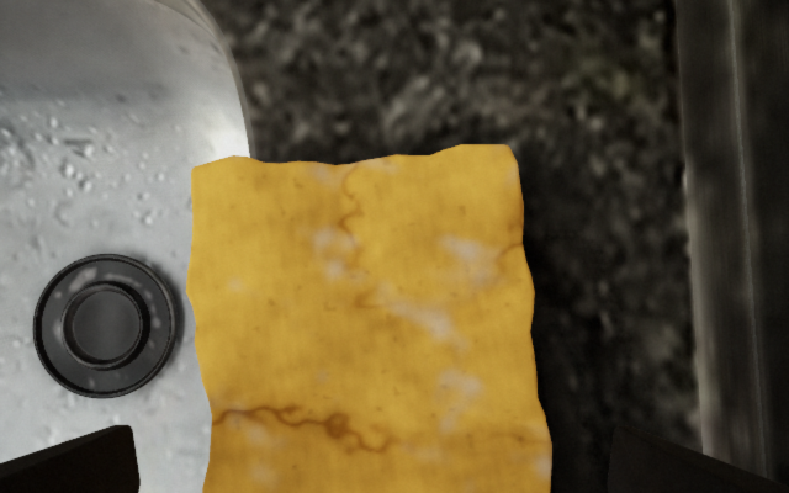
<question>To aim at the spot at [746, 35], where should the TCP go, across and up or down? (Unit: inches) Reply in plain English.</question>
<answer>Depth aside, aligning with the spot at [746, 35] needs a move of 3.2 inches to the right and 3.1 inches up.</answer>
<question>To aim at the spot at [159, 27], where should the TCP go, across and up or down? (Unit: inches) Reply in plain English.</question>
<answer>Depth aside, aligning with the spot at [159, 27] needs a move of 3.1 inches to the left and 3.7 inches up.</answer>
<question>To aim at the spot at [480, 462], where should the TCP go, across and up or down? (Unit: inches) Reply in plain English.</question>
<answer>Depth aside, aligning with the spot at [480, 462] needs a move of 0.8 inches to the right and 0.2 inches down.</answer>
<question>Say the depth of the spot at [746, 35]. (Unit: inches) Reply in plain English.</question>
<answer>From where the picture was taken, the spot at [746, 35] is about 4.2 inches away.</answer>
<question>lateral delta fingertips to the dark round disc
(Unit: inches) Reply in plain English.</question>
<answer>The left/right displacement of the dark round disc relative to the tool tip is 6.1 inches to the left.</answer>
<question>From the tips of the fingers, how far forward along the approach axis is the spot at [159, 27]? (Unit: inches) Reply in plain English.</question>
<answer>The fingertips would come level with the spot at [159, 27] after a forward move of 4.1 inches.</answer>
